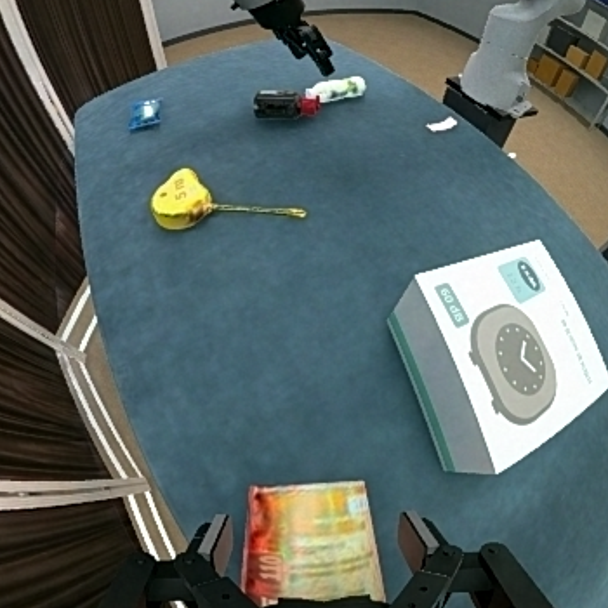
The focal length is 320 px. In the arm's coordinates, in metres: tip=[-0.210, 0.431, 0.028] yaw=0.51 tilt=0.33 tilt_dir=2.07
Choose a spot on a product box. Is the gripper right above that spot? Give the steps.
Product box: pixel (504, 330)
Spot straight below the gripper: (313, 515)
Offset right in the image ≈ 0.151 m
Offset up in the image ≈ 0.118 m
Image right, in the arm's axes = (cos(yaw), sin(yaw)) = (cos(0.51), sin(0.51)) = (0.873, 0.488)
Image up, in the arm's axes = (-sin(yaw), cos(yaw)) = (-0.488, 0.873)
Move = offset right · image right + offset up · image up = 0.151 · (0.873, 0.488) + 0.118 · (-0.488, 0.873) = (0.074, 0.177) m
Goal = tip + move = (-0.210, 0.431) + (0.074, 0.177) = (-0.136, 0.608) m
Distance to move = √(0.074² + 0.177²) = 0.192 m
Lined up (within 0.02 m)? 0.192 ≥ 0.02, so no
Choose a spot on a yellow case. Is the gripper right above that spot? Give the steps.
Yellow case: pixel (181, 193)
Spot straight below the gripper: (313, 515)
Offset right in the image ≈ -0.154 m
Offset up in the image ≈ 0.319 m
Image right, in the arm's axes = (cos(yaw), sin(yaw)) = (cos(0.51), sin(0.51)) = (0.873, 0.488)
Image up, in the arm's axes = (-sin(yaw), cos(yaw)) = (-0.488, 0.873)
Move = offset right · image right + offset up · image up = -0.154 · (0.873, 0.488) + 0.319 · (-0.488, 0.873) = (-0.290, 0.203) m
Goal = tip + move = (-0.210, 0.431) + (-0.290, 0.203) = (-0.500, 0.634) m
Distance to move = √((-0.290)² + 0.203²) = 0.354 m
Lined up (within 0.02 m)? 0.354 ≥ 0.02, so no
